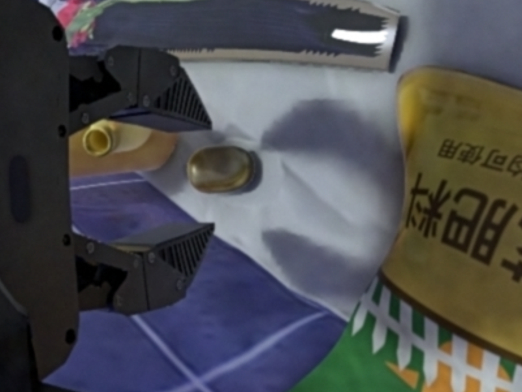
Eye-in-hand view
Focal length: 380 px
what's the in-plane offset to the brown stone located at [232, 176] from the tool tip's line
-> Right by 0.013 metres and down by 0.001 metres
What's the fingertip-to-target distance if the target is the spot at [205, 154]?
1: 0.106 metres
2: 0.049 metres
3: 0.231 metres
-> 2
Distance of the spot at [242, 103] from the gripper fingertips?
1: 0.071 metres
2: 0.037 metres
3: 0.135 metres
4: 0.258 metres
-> 1
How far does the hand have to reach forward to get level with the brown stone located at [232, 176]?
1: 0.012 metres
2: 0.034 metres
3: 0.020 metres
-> 2
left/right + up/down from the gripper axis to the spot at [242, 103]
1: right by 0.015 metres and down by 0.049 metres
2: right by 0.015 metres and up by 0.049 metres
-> 2
